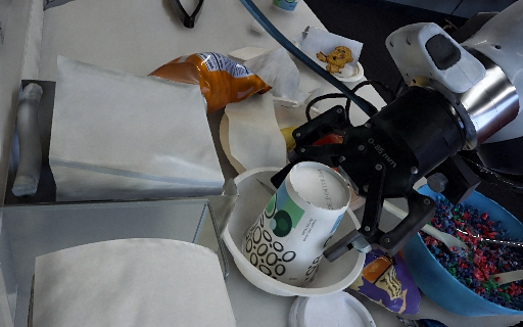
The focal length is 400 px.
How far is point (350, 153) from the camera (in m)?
0.380
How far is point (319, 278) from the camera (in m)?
0.420
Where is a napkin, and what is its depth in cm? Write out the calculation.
Location: (134, 125)
Edges: (54, 107), (211, 133)
Size in the image = sqrt((211 - 54)^2 + (133 - 107)^2) = 159 px
Physical size ≈ 12.5 cm
Distance from the camera = focal length * physical size / size in the image = 400 * 12.5 / 159 = 31.4 cm
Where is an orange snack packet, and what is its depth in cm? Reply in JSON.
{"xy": [238, 81], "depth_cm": 55.4}
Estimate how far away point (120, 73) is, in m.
0.357
